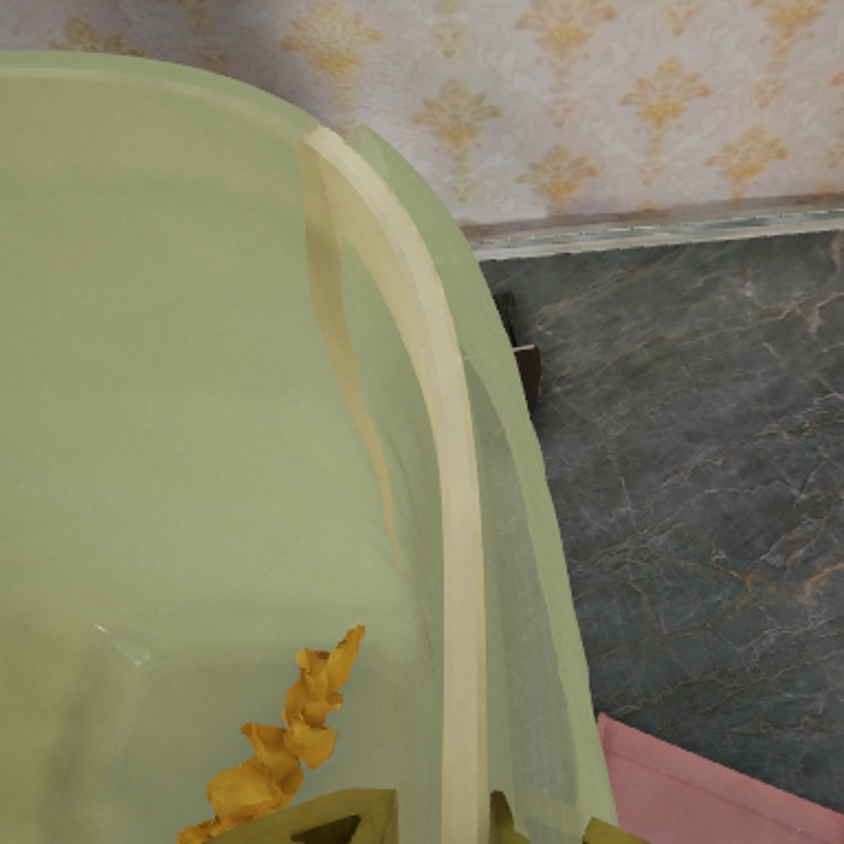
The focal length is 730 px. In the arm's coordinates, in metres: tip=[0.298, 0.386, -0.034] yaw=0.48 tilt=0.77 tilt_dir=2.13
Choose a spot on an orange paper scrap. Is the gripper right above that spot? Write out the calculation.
Orange paper scrap: at (317, 746)
Spot straight below the gripper: (465, 804)
Offset right in the picture ≈ -0.082 m
Offset up in the picture ≈ 0.021 m
Picture right, in the arm's axes = (cos(yaw), sin(yaw)) = (cos(0.48), sin(0.48)) = (0.887, 0.462)
Picture up, in the arm's axes = (-sin(yaw), cos(yaw)) = (-0.462, 0.887)
Move = offset right * picture right + offset up * picture up = -0.082 * (0.887, 0.462) + 0.021 * (-0.462, 0.887) = (-0.082, -0.019) m
Goal = tip + move = (0.298, 0.386) + (-0.082, -0.019) = (0.216, 0.367) m
Length of the move = sqrt((-0.082)^2 + (-0.019)^2) = 0.084 m
Lined up (within 0.02 m)? 0.084 >= 0.02, so no
